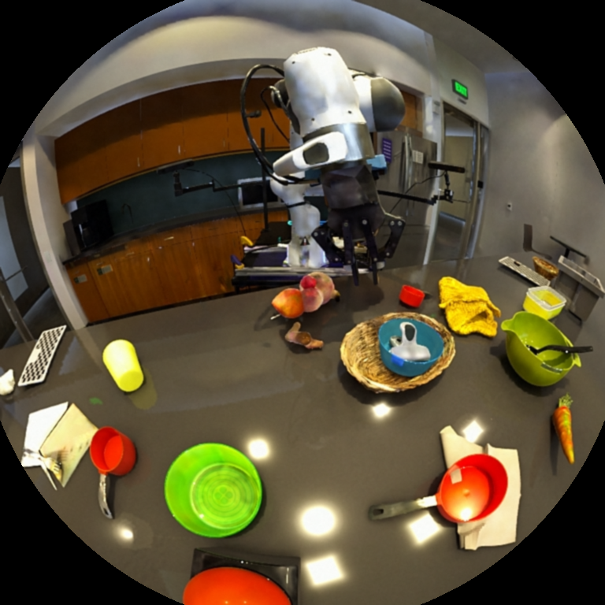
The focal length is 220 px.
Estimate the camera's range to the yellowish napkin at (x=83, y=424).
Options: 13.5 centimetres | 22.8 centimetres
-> 22.8 centimetres
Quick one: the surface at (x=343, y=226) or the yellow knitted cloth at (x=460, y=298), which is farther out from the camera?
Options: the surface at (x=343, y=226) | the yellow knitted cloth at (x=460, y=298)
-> the yellow knitted cloth at (x=460, y=298)
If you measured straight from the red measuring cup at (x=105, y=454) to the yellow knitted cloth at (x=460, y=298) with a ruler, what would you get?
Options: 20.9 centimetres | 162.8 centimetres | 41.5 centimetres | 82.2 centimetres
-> 82.2 centimetres
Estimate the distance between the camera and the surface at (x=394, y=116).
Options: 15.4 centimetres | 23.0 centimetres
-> 23.0 centimetres
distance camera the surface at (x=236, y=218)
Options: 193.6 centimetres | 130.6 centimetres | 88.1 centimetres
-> 193.6 centimetres
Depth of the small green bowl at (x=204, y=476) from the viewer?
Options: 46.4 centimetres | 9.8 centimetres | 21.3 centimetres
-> 21.3 centimetres
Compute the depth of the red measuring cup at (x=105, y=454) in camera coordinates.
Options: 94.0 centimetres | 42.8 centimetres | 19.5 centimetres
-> 19.5 centimetres
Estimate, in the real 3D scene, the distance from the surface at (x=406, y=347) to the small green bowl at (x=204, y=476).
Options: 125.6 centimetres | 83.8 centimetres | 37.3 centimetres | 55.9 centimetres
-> 37.3 centimetres
